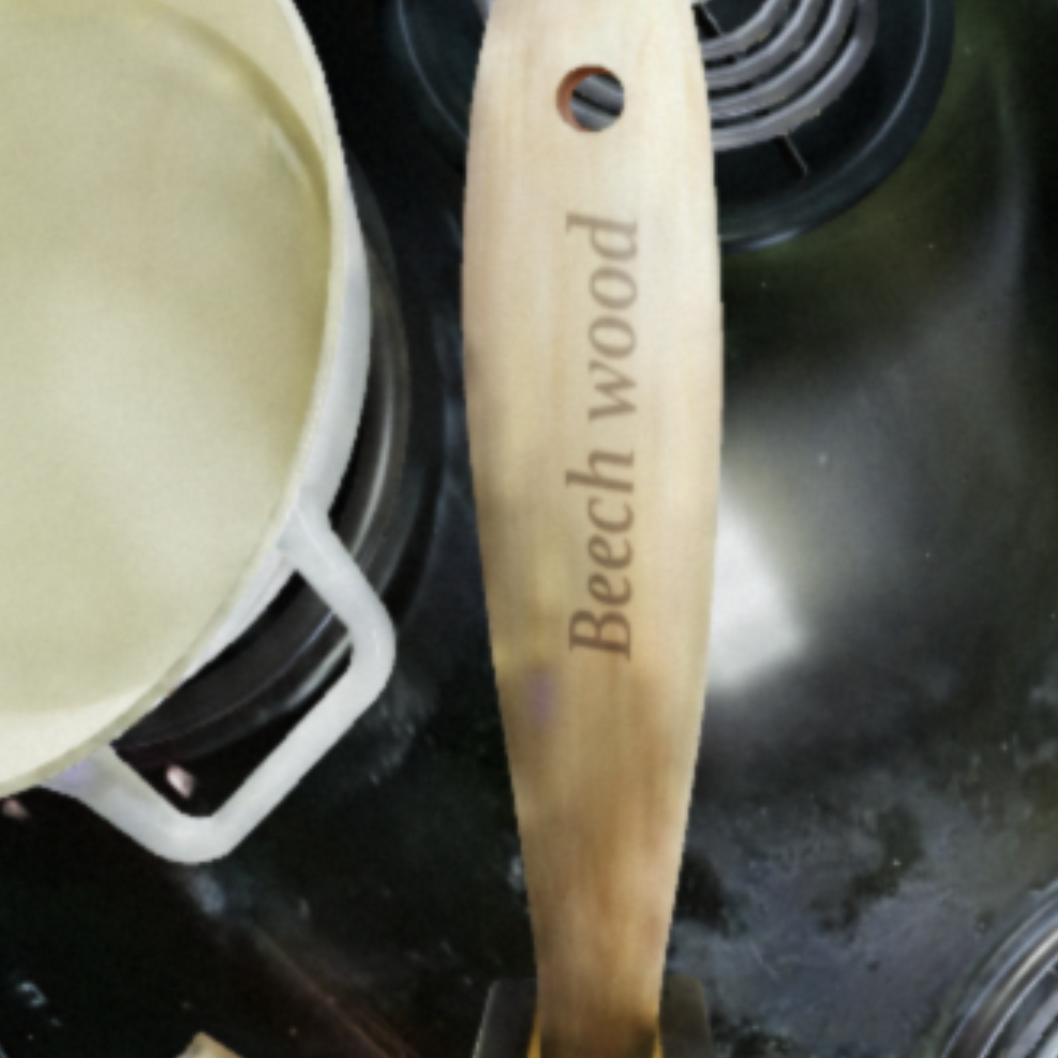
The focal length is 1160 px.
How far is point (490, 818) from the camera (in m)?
0.34
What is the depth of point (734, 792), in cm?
34.4
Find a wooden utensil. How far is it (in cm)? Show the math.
Pixel: (625, 683)
Edges: (488, 612), (710, 612)
Apparent size = 710 - 488 = 222 px
True size ≈ 2.0 cm
Distance = focal length * true size / apparent size = 1160 * 2.0 / 222 = 10.5 cm
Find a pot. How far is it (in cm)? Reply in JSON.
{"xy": [4, 406], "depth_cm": 31.0}
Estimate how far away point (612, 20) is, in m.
0.09
